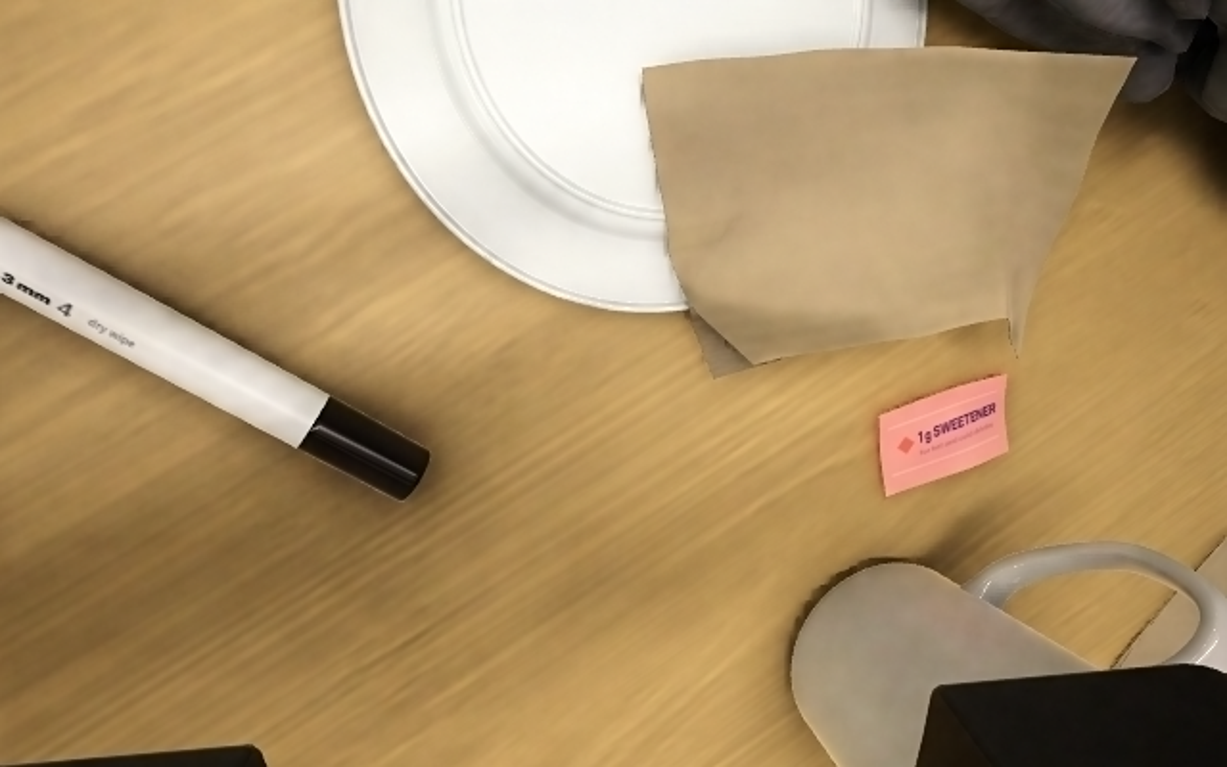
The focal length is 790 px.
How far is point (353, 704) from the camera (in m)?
0.27
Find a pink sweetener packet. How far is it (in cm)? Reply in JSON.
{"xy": [925, 449], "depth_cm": 30.3}
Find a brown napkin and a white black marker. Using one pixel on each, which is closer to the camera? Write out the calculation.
Brown napkin: pixel (957, 169), depth ≈ 24.6 cm
White black marker: pixel (196, 353), depth ≈ 21.6 cm
Depths: 21.6 < 24.6
Closer: white black marker
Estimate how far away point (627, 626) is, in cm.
28.9
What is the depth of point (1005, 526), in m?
0.33
